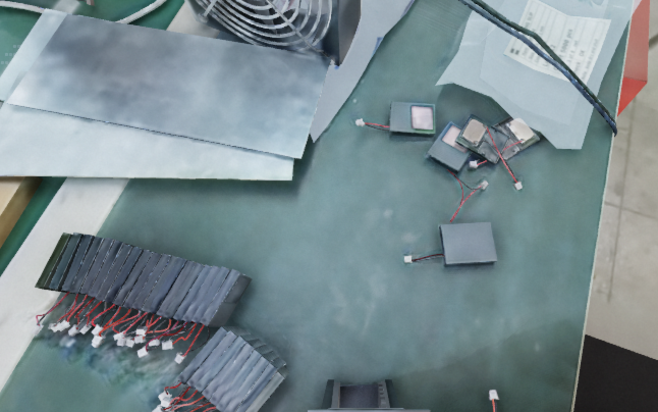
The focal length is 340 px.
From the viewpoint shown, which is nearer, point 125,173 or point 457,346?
point 457,346

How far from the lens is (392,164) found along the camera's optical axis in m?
0.227

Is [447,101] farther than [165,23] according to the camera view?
No

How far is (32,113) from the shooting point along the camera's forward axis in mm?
240

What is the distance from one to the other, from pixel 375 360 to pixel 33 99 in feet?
0.902

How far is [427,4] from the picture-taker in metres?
0.272

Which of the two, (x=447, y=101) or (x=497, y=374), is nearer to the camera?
(x=497, y=374)

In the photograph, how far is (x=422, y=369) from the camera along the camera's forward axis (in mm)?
184

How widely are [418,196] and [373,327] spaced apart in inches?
3.44

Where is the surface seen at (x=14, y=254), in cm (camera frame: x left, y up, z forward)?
(19.2, -3.1, 22.3)

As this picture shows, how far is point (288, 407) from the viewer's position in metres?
0.183

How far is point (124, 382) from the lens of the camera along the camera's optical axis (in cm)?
19.3

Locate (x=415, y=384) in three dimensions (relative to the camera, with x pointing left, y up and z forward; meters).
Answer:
(-0.049, -0.100, 0.181)

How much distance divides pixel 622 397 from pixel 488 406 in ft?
1.839

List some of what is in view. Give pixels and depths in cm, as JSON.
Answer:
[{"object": "long grey plate", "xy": [182, 103], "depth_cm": 23.2}]

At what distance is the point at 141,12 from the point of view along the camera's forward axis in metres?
0.279

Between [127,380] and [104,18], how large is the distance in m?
0.267

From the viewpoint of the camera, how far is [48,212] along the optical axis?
23.1cm
